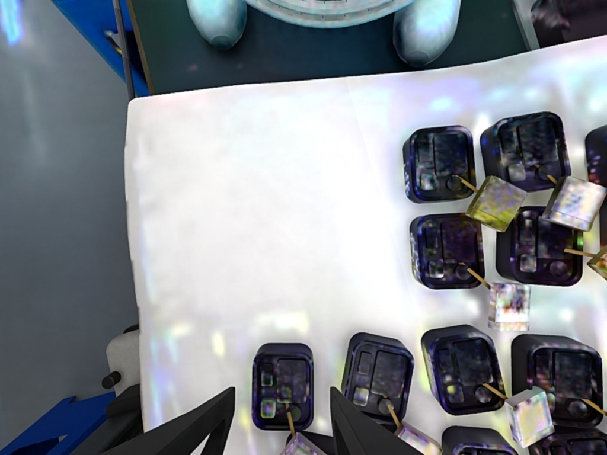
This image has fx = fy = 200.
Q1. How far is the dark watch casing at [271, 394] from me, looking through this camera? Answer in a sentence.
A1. The photo places the dark watch casing at [271, 394] at a depth of 13.3 centimeters.

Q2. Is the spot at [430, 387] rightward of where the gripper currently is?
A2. yes

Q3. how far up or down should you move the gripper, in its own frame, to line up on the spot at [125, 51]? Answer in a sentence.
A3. The gripper's vertical error to the spot at [125, 51], expressed in its own frame, is 25.2 centimeters up.

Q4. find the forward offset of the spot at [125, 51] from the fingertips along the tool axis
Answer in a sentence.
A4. The fingertips would draw level with the spot at [125, 51] after a forward move of 4.2 centimeters.

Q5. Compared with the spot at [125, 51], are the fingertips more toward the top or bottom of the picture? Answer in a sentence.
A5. The fingertips are closer to the bottom edge than the spot at [125, 51].

